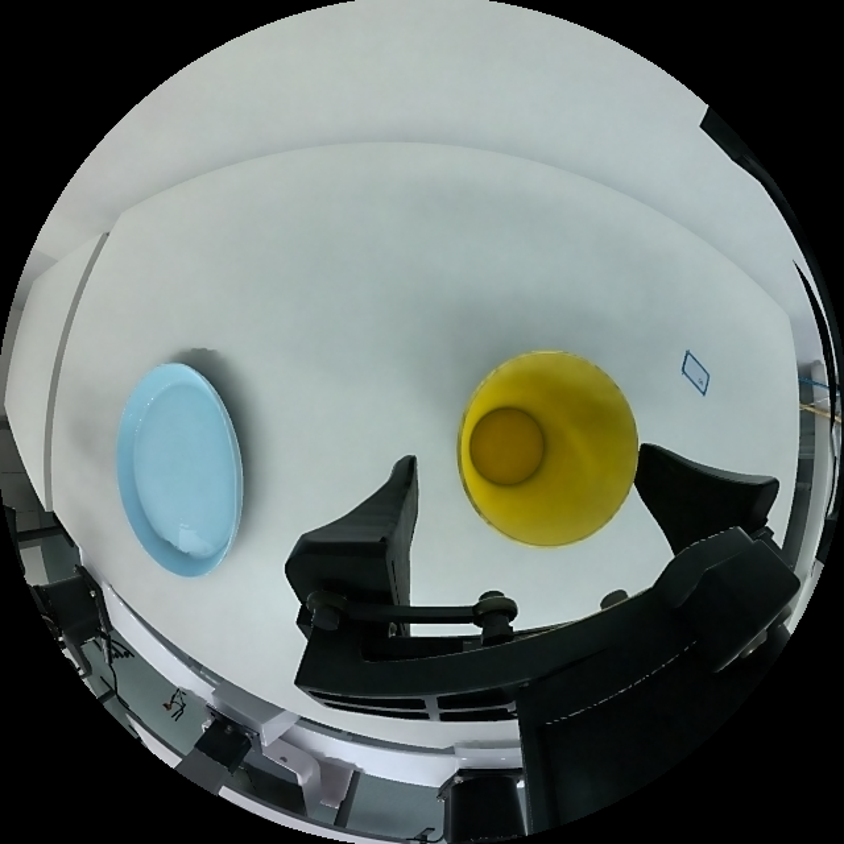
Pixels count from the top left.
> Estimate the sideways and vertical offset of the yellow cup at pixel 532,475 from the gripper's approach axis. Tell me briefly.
You'd move 1.7 cm right and 3.6 cm down.
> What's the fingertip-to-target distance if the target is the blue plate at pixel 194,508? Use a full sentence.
The straight-line distance between the gripper tips and the blue plate at pixel 194,508 is 26.0 cm.
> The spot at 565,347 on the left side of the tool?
No.
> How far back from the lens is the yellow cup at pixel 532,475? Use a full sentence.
From the lens, the yellow cup at pixel 532,475 is about 17.7 cm away.
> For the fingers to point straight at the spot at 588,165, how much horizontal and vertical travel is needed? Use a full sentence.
You point straight at the spot at 588,165 after moving 10.6 cm right and 22.8 cm up.
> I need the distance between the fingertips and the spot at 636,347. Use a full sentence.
The Euclidean distance from the gripper fingertips to the spot at 636,347 is 15.2 cm.
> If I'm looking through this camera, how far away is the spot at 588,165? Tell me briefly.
The spot at 588,165 sits 17.6 cm from the camera.
